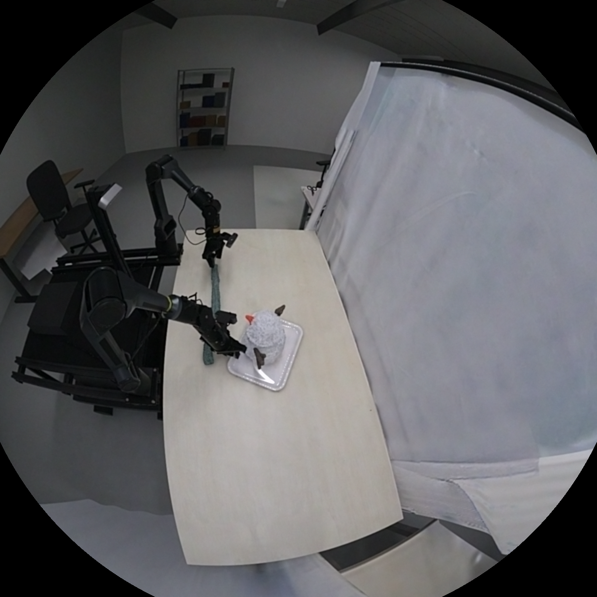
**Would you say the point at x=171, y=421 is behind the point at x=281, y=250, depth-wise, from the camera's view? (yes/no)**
No

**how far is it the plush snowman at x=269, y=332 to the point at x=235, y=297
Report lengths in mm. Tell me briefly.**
It comes to 329mm.

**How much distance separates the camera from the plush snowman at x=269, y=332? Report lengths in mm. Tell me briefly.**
It's roughly 617mm from the lens.

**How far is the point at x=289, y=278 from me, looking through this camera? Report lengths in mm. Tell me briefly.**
About 998mm.

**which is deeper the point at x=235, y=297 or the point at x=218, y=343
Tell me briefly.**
It's the point at x=235, y=297.

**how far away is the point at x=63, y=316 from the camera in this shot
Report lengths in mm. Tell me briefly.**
Looks like 557mm.

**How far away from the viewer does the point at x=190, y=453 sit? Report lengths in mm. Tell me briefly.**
514mm, roughly.

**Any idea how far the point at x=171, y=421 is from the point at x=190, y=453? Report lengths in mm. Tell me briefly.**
114mm

